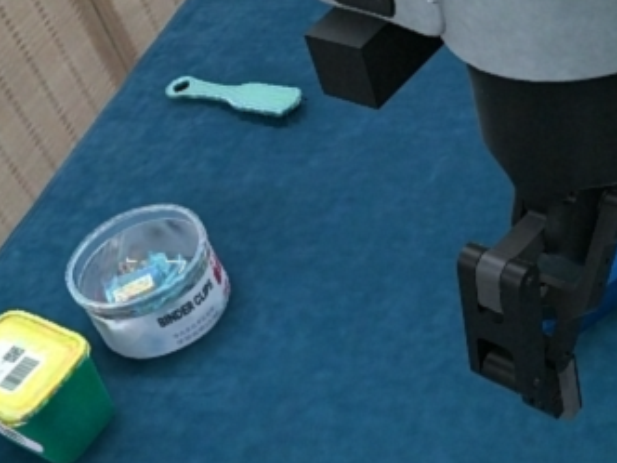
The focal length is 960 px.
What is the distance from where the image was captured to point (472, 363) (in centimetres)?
34.3

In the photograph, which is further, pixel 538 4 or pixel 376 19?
pixel 376 19

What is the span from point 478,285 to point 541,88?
0.226 feet

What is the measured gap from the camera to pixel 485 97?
11.91 inches

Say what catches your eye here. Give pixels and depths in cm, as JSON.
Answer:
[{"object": "clear round tub", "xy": [125, 331], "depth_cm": 68.5}, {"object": "green tub", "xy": [80, 426], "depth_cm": 64.5}]

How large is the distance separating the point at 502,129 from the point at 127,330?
436 mm

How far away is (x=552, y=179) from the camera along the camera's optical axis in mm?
304

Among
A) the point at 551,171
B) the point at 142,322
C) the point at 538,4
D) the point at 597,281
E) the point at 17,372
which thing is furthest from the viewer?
the point at 142,322

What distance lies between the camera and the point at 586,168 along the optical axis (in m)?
0.296

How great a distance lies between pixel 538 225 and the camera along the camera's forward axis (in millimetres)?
319

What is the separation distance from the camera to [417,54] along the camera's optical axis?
0.334 meters

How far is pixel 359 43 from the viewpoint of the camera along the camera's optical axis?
1.025 ft

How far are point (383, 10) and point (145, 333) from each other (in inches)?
16.85

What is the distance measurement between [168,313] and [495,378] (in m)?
0.377

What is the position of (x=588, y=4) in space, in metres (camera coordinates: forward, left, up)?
(0.249, -0.072, 0.058)

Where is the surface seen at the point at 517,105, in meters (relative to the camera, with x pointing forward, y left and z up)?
(0.290, -0.063, 0.038)

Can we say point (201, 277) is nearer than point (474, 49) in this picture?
No

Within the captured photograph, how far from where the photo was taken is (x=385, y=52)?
12.62 inches
